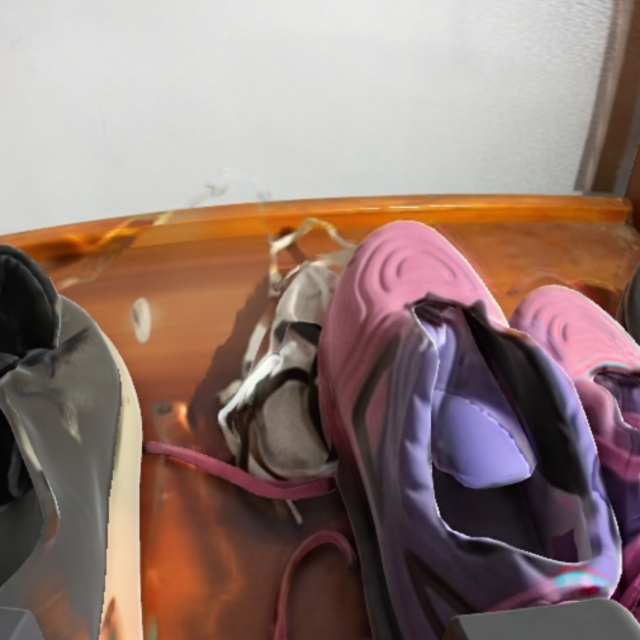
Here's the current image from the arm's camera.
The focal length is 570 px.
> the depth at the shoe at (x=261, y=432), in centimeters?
about 31.5 centimeters
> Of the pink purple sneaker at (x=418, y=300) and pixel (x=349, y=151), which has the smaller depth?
the pink purple sneaker at (x=418, y=300)
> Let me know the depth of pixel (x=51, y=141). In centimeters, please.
about 49.2 centimeters
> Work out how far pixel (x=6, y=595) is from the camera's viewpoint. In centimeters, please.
about 14.0 centimeters
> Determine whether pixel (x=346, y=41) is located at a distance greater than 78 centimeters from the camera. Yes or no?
no
